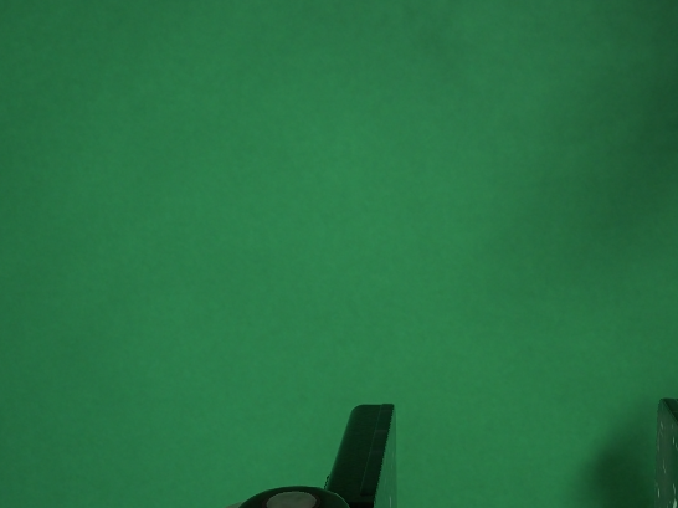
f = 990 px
Fingers up or down in cam image for pixel (425, 506) ... Down
lateral move to align with pixel (158, 395) ... 9.0 cm left
TCP to pixel (158, 395) along tool axis ... 11.6 cm
